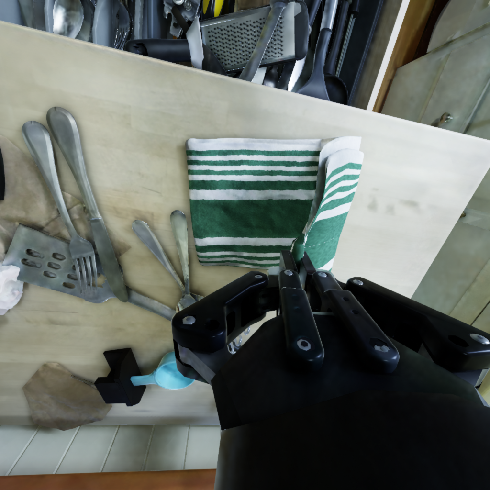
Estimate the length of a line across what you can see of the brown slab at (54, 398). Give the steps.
Actual span ≈ 15.3 cm
Opposite edges: (26, 383), (96, 421)
Span in the image = √((96 - 26)² + (421 - 383)²) = 80 px
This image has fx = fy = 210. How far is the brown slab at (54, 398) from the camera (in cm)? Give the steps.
Distance from the camera = focal length · actual span / span in the image = 210 · 15.3 / 80 = 40.2 cm
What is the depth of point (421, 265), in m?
0.346
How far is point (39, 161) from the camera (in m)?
0.228
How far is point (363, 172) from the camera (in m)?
0.275
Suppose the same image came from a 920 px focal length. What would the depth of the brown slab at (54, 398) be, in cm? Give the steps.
Distance from the camera = focal length · actual span / span in the image = 920 · 15.3 / 80 = 175.9 cm
